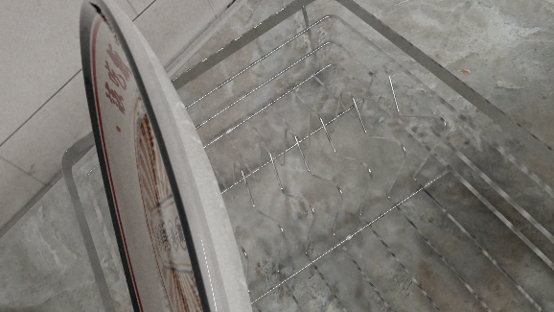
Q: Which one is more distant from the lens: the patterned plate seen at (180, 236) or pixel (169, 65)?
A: pixel (169, 65)
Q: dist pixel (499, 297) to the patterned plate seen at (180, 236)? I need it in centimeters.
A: 30.5 centimetres
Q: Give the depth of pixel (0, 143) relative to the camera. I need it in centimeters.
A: 41.3 centimetres
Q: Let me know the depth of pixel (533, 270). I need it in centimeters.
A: 32.9 centimetres
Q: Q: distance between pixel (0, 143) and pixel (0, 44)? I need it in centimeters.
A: 11.5 centimetres
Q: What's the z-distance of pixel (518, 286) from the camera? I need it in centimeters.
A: 29.8 centimetres
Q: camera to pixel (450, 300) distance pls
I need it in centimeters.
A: 32.9 centimetres
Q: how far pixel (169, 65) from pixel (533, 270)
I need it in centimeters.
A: 47.5 centimetres
